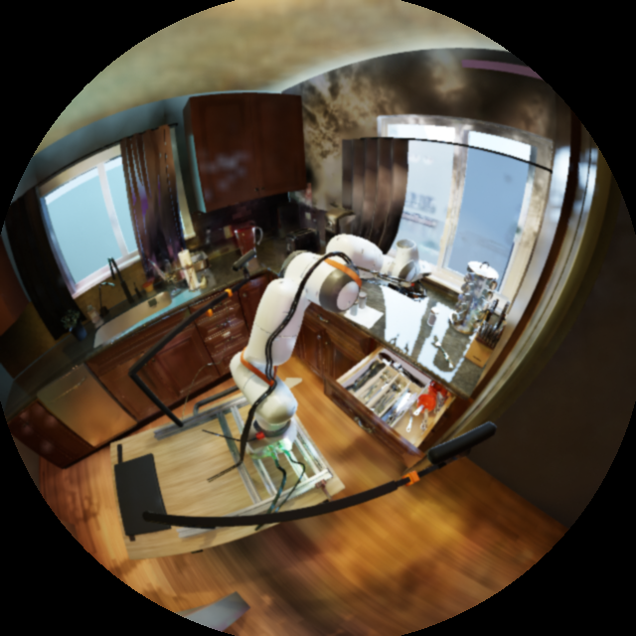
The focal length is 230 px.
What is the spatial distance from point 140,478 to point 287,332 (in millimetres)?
965

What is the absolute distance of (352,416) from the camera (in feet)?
2.908

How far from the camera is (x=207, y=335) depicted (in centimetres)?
154.4

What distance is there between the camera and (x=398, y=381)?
0.966 metres

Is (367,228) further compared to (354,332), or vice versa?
(367,228)

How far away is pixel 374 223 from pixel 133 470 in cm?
189.5

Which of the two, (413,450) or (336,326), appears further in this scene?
(336,326)

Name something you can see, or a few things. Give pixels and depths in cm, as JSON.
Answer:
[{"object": "silver spice rack", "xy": [471, 307], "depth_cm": 92.0}, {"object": "open cutlery drawer", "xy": [382, 431], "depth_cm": 74.2}, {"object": "cutlery tray", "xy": [426, 380], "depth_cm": 95.1}, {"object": "dark curtain", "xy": [367, 162], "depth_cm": 115.8}, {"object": "narrow drawer", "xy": [229, 336], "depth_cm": 168.5}, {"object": "pitcher", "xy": [242, 238], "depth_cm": 161.0}]

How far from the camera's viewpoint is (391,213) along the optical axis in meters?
1.218

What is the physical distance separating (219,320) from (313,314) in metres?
0.716

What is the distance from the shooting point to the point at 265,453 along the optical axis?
2.358 feet

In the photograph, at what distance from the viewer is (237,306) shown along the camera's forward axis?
1619mm

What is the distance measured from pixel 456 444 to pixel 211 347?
5.533 ft

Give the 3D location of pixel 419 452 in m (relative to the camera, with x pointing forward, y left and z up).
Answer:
(0.623, -0.347, -0.459)

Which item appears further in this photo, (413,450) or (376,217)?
(376,217)

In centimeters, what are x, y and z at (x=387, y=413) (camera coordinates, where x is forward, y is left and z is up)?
(84.2, -28.3, -39.3)

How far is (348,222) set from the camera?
145.0 cm

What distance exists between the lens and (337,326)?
4.218ft
